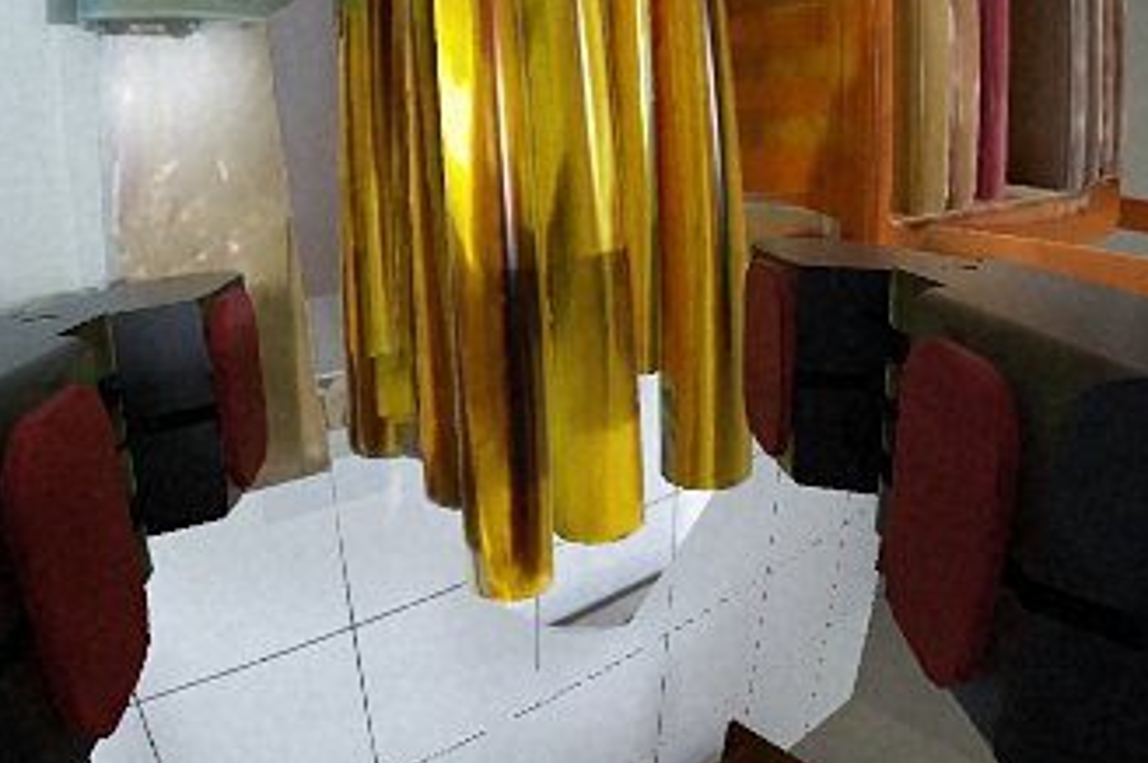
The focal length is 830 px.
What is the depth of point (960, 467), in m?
0.07
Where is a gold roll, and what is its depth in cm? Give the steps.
Location: (470, 183)
Edges: (437, 37), (521, 33)
Size in the image = sqrt((521 - 437)^2 + (37 - 33)^2) = 84 px
True size ≈ 1.7 cm
Depth = focal length * true size / size in the image = 830 * 1.7 / 84 = 16.8 cm
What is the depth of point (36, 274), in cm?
17.4
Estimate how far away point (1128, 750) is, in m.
0.05
